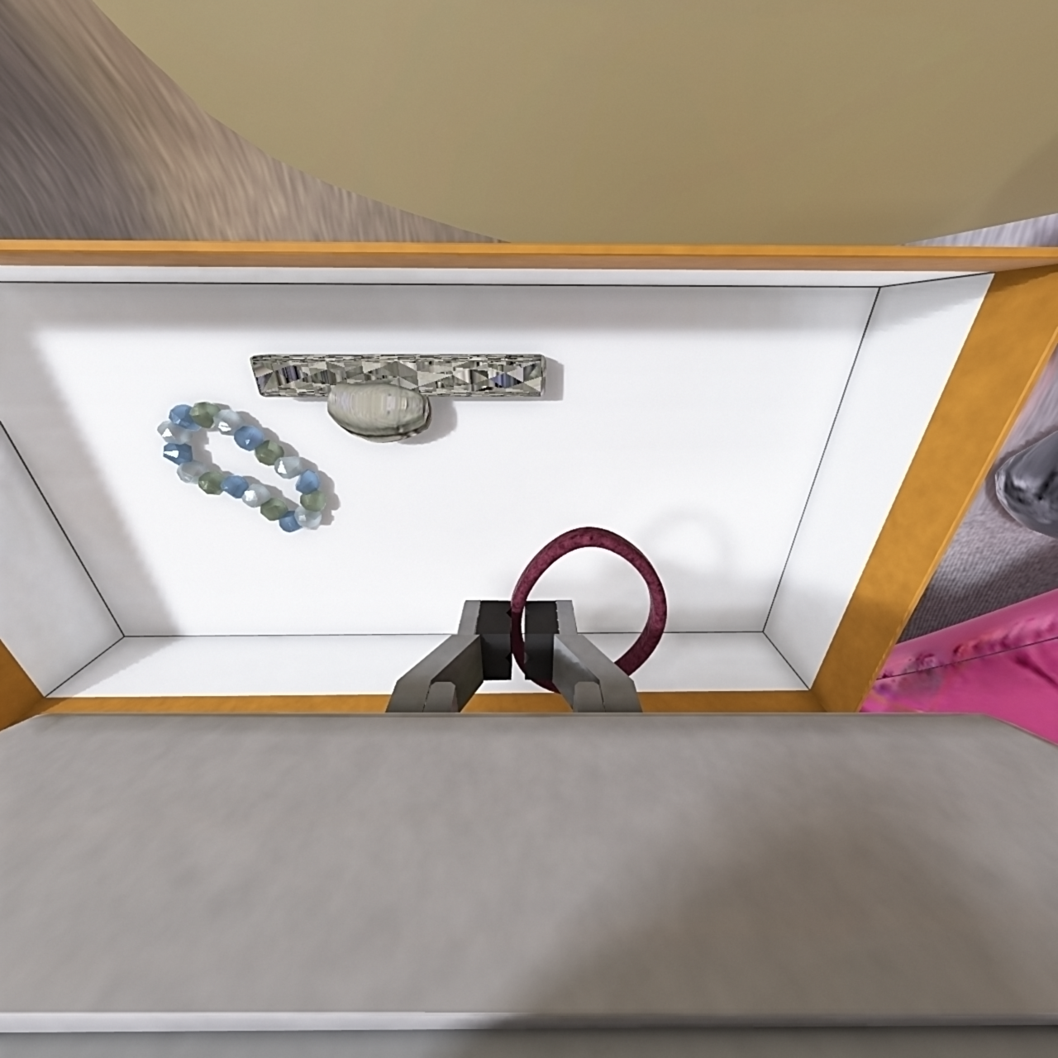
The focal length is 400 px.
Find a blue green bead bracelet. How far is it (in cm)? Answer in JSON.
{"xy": [243, 434], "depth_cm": 16.2}
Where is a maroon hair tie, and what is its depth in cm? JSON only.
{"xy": [614, 539], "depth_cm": 10.7}
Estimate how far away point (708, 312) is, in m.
0.153
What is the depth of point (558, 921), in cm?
4.9
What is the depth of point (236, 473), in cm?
17.9
